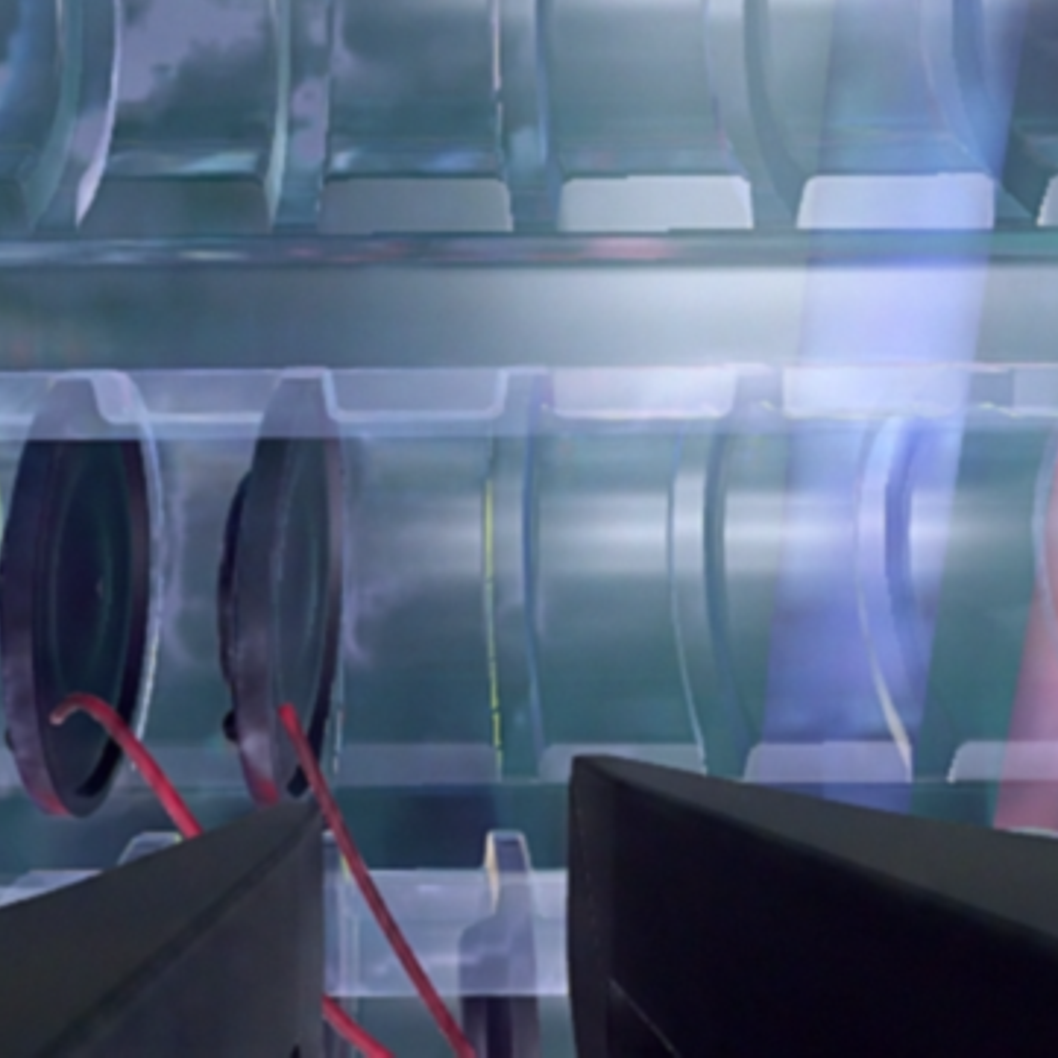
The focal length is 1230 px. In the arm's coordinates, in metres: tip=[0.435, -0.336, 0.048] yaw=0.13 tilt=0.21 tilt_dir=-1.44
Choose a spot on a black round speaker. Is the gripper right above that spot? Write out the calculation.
Black round speaker: at (71, 634)
Spot straight below the gripper: (431, 485)
Offset right in the image ≈ -0.032 m
Offset up in the image ≈ -0.003 m
Image right, in the arm's axes = (cos(yaw), sin(yaw)) = (cos(0.13), sin(0.13)) = (0.992, 0.130)
Image up, in the arm's axes = (-sin(yaw), cos(yaw)) = (-0.130, 0.992)
Move = offset right * image right + offset up * image up = -0.032 * (0.992, 0.130) + (-0.003) * (-0.130, 0.992) = (-0.031, -0.007) m
Goal = tip + move = (0.435, -0.336) + (-0.031, -0.007) = (0.404, -0.343) m
Length of the move = sqrt((-0.031)^2 + (-0.007)^2) = 0.032 m
Lined up (within 0.02 m)? 0.032 >= 0.02, so no
